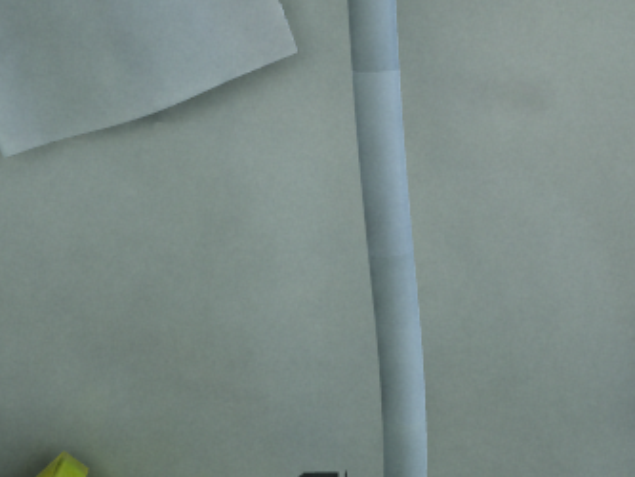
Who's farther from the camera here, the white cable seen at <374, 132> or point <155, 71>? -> point <155, 71>
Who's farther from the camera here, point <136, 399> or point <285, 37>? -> point <136, 399>
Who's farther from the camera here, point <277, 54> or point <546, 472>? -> point <546, 472>
